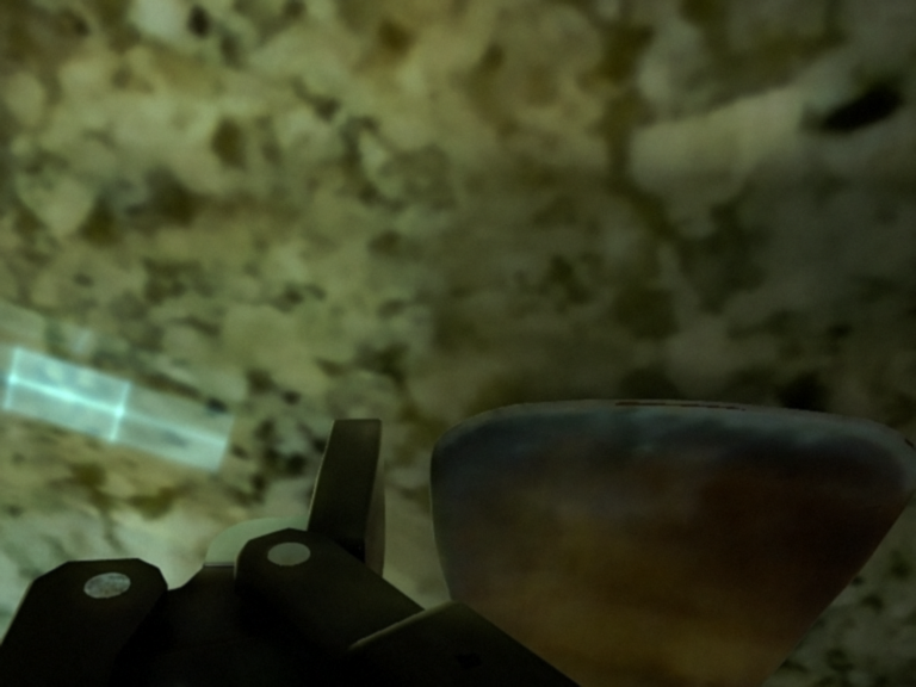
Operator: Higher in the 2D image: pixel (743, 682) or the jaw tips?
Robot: the jaw tips
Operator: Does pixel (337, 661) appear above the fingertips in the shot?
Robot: no
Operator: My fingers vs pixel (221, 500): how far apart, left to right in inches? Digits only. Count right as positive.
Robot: -3.0
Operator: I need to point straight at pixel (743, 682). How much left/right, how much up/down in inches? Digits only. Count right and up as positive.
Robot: +0.9, -2.2
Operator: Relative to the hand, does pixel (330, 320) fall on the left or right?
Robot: left
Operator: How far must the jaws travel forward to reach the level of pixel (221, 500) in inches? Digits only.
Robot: 0.5
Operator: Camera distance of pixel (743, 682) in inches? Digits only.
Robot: 7.9
